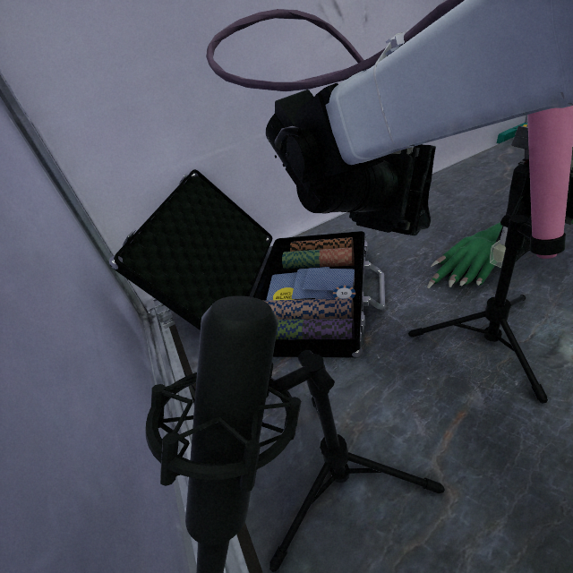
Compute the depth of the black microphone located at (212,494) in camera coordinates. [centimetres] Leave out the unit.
23.1
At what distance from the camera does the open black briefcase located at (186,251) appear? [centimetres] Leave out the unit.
61.2
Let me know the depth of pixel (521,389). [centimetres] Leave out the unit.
45.5
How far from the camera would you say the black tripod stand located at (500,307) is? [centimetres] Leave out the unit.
46.9
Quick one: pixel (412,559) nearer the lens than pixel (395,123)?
no
